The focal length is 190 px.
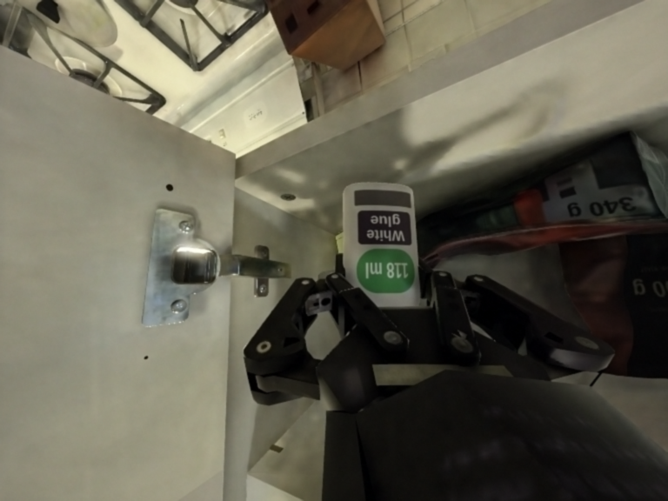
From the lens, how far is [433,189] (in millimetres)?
198

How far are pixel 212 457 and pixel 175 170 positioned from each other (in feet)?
0.57

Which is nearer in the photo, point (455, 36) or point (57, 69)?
point (455, 36)

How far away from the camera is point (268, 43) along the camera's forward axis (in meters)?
0.45

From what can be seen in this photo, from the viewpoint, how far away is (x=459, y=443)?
0.03 m

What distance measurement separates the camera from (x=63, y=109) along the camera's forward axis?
0.09 meters

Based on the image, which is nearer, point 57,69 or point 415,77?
point 415,77

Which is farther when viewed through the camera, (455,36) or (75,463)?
(455,36)

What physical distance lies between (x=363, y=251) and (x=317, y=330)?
0.16 m

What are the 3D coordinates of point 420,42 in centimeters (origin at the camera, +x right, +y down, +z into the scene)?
(18.3, -44.1, 40.8)

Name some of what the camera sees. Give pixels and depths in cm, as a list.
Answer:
- grate (20, 30): 39.9 cm

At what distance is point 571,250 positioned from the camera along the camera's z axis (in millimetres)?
224

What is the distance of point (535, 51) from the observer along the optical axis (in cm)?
8.2

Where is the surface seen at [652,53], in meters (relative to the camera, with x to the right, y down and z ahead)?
(0.142, -0.088, 0.086)

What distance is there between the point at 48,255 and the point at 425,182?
0.790ft

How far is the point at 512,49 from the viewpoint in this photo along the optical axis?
0.08 m

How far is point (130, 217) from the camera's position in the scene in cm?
10.3

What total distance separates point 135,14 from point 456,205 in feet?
2.35
